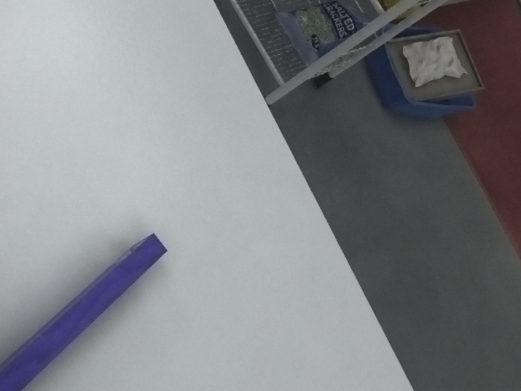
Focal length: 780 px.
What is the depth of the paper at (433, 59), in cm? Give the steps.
Actual size: about 10.3 cm
Edge pixels: (429, 40), (438, 78)
Size in pixels = sqrt((438 - 429)^2 + (78 - 40)^2) = 39 px
Distance = focal length * actual size / size in pixels = 780 * 10.3 / 39 = 206.0 cm
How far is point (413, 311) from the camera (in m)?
1.696
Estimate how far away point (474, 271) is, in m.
1.898
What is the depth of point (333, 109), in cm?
182.3
